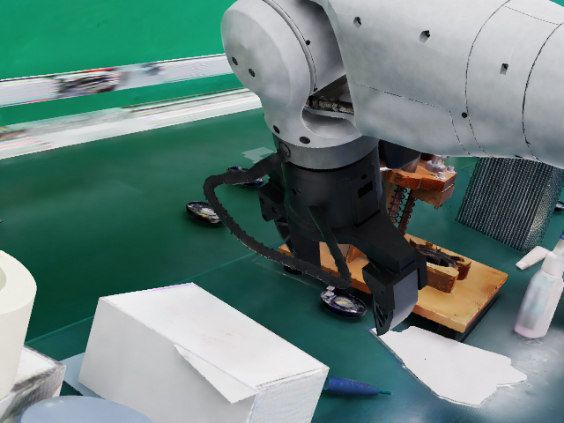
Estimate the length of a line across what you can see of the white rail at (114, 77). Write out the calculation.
Actual span ≈ 2.7 cm
Opposite edges: (113, 67), (116, 90)
Span in the image = √((116 - 113)² + (90 - 67)²) = 23 px
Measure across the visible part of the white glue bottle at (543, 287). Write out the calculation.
Actual span ≈ 3.3 cm
Opposite edges: (529, 282), (561, 294)
Span in the image = √((561 - 529)² + (294 - 282)²) = 34 px
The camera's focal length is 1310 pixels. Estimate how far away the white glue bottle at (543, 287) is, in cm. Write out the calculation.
Depth = focal length × actual span / span in the image = 1310 × 3.3 / 34 = 127.1 cm
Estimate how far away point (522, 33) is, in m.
0.684
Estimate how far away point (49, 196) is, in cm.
121.2
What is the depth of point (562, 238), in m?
1.194
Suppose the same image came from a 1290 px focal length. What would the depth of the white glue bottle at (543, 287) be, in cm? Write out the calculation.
Depth = focal length × actual span / span in the image = 1290 × 3.3 / 34 = 125.2 cm
